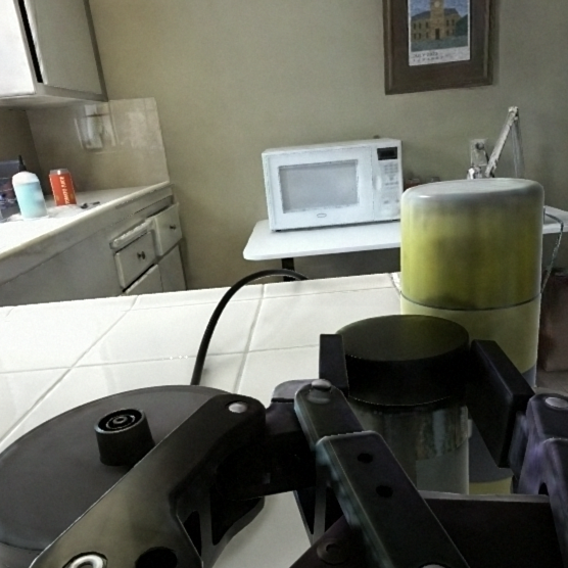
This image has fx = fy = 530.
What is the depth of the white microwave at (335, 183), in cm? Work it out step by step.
Actual size ~ 53.5 cm
Edges: (265, 190), (403, 178)
Size in the image = sqrt((403 - 265)**2 + (190 - 178)**2) = 139 px
Distance = focal length * actual size / size in the image = 530 * 53.5 / 139 = 204.0 cm
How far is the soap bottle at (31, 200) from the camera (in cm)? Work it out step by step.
Actual size ~ 13.4 cm
Edges: (23, 171), (36, 219)
Size in the image = sqrt((36 - 23)**2 + (219 - 171)**2) = 50 px
Distance = focal length * actual size / size in the image = 530 * 13.4 / 50 = 142.0 cm
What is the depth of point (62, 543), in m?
0.079
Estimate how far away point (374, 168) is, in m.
2.048
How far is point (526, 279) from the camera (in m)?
0.196
